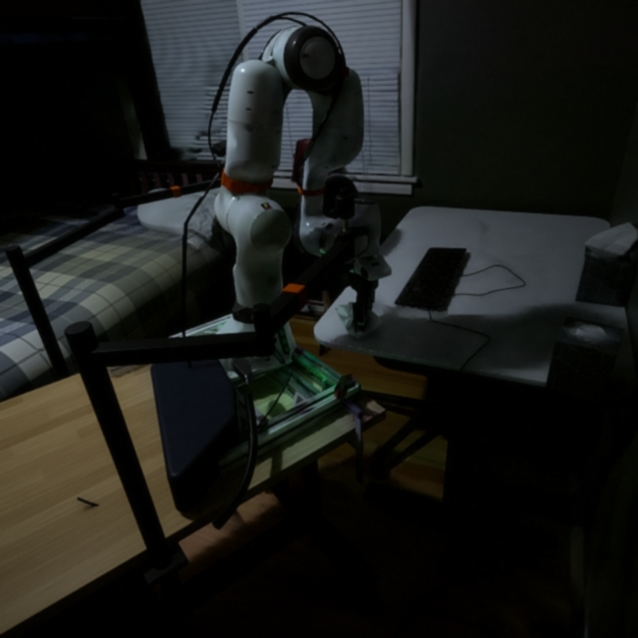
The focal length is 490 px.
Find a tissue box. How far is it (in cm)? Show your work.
Pixel: (586, 371)
Edges: (572, 395), (593, 322)
Apparent span = √((593 − 572)² + (395 − 322)²) = 76 px
Real span ≈ 17.0 cm
Distance from the camera = focal length × real span / apparent span = 490 × 17.0 / 76 = 109.6 cm
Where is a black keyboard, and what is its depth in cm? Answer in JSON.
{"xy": [428, 279], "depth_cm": 157.8}
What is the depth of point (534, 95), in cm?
193.5
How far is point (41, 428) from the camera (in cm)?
109.3
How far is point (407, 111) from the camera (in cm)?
214.1
